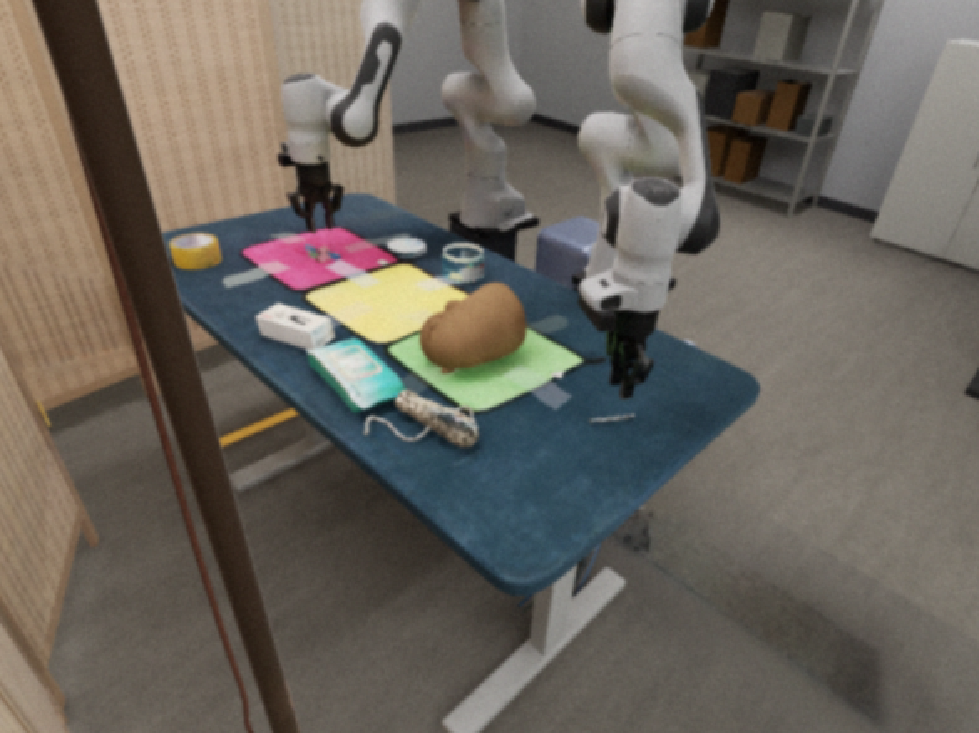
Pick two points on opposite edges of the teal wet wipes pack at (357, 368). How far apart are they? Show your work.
True span: about 9.9 cm
Opposite edges: (334, 389), (374, 353)
Span in pixels = sqrt((374 - 334)^2 + (389 - 353)^2) = 54 px
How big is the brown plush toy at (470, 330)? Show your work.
True span: about 20.7 cm
Opposite edges: (421, 352), (523, 308)
Span in pixels = sqrt((523 - 421)^2 + (352 - 308)^2) = 111 px
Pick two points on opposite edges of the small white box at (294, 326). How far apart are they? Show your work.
True span: about 14.4 cm
Opposite edges: (257, 315), (332, 338)
Span in pixels = sqrt((332 - 257)^2 + (338 - 315)^2) = 78 px
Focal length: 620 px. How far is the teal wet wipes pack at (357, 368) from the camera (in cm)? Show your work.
Depth = focal length * true span / span in pixels = 620 * 9.9 / 54 = 113.7 cm
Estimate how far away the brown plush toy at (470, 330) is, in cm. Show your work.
Depth = focal length * true span / span in pixels = 620 * 20.7 / 111 = 115.6 cm
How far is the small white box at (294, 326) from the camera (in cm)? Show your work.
Depth = focal length * true span / span in pixels = 620 * 14.4 / 78 = 114.5 cm
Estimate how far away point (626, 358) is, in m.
0.98
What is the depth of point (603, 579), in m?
1.64
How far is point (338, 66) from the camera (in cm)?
218.9
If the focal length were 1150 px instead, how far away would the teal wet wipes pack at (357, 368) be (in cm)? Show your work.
Depth = focal length * true span / span in pixels = 1150 * 9.9 / 54 = 210.8 cm
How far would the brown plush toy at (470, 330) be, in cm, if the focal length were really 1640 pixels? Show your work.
Depth = focal length * true span / span in pixels = 1640 * 20.7 / 111 = 305.8 cm
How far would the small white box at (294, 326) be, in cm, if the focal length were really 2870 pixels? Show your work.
Depth = focal length * true span / span in pixels = 2870 * 14.4 / 78 = 529.8 cm
